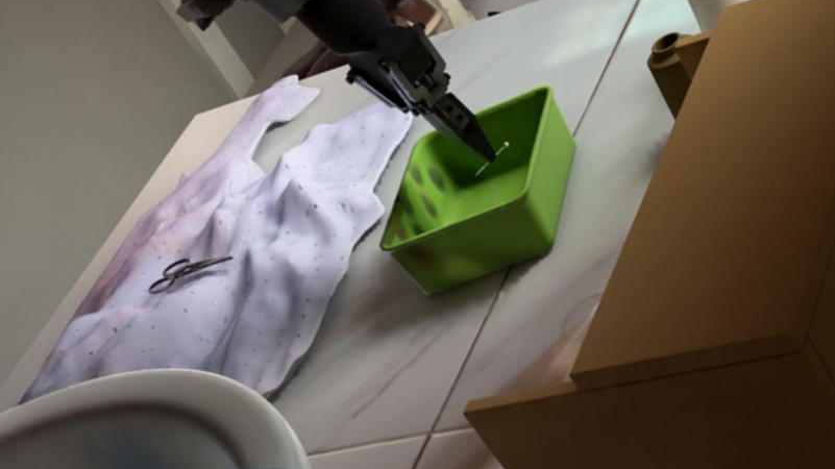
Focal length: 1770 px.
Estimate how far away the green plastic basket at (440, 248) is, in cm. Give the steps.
Actual span: about 15.7 cm
Edge pixels: (381, 235), (574, 155)
Span in pixels = sqrt((574 - 381)^2 + (235 - 155)^2) = 209 px
Depth = focal length * actual span / span in pixels = 1770 * 15.7 / 209 = 133.0 cm
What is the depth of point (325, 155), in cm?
153.7
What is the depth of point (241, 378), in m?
1.31
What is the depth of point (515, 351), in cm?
117.1
